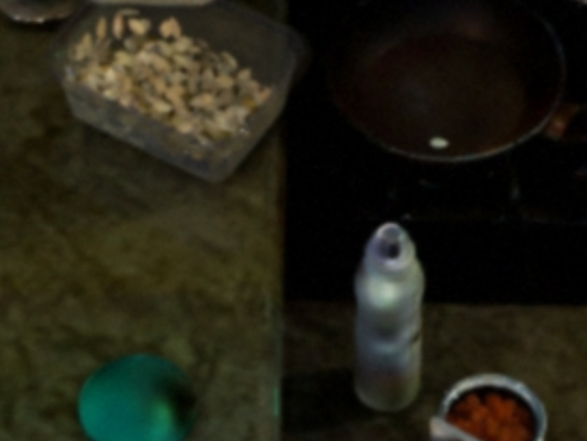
### What is the distance between the camera and the dark frying pan near <441, 37>? Report lengths in m. Digits only.
2.23

### What is the true 3D distance from the white bottle near <379, 373> to the dark frying pan near <441, 37>? Report lengths in m. Digits only.
0.35

### From the camera, how far is the spot at <297, 254>? Report lengths in m. Digits only.
2.16

### For the log: distance between the stove grate near <327, 203> and the spot at <35, 168>? Report lengths in m. Digits only.
0.28

### Work out how far the spot at <323, 267> is from the camera's viewpoint. Report lengths in m. Digits only.
2.15

### How far does the camera sit from the stove grate near <327, 203>? Report lengths in m. Digits only.
2.16

### what is distance of the spot at <293, 160> to the camera
Report lengths in m. Digits only.
2.22

### What depth does the camera see the spot at <315, 379> at? Report lengths in m. Digits only.
2.09

